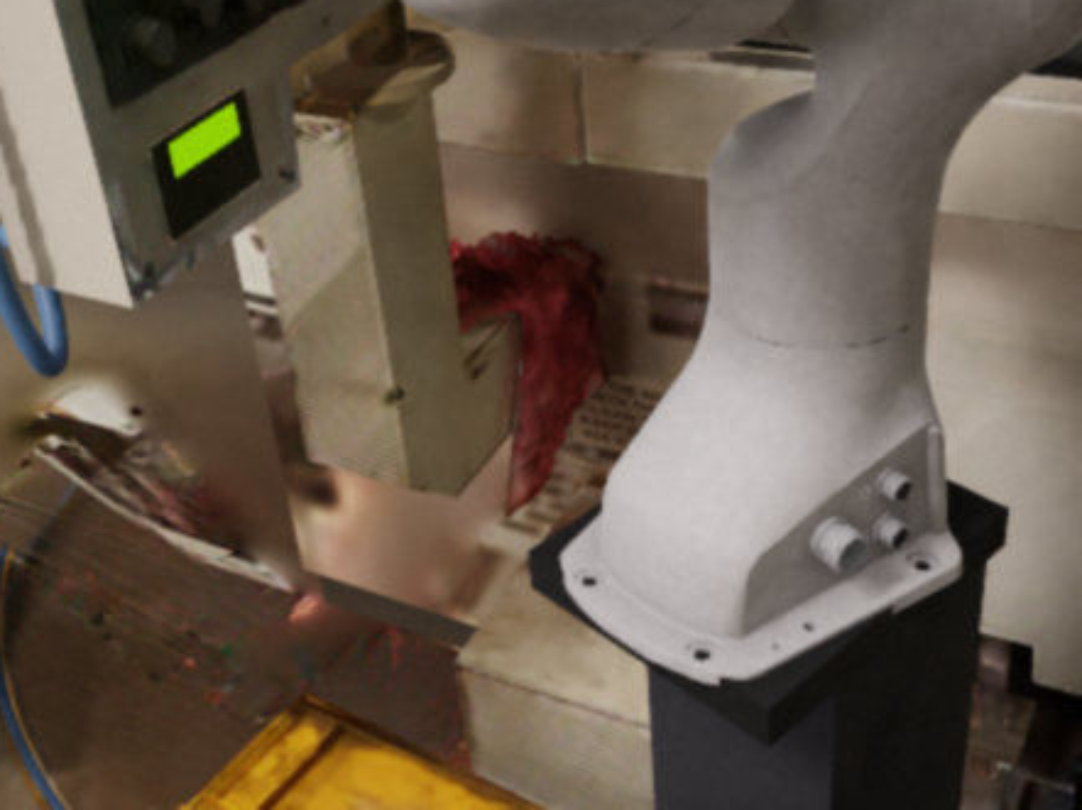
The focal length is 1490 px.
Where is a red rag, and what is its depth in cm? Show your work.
Pixel: (552, 282)
Endpoints: (524, 237), (552, 467)
Apparent size = sqrt((552 - 524)^2 + (467 - 237)^2) = 232 px
Actual size ≈ 20.7 cm
Depth = focal length * actual size / apparent size = 1490 * 20.7 / 232 = 132.9 cm
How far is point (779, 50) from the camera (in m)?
1.10
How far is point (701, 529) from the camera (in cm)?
74.0
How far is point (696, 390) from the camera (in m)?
0.78
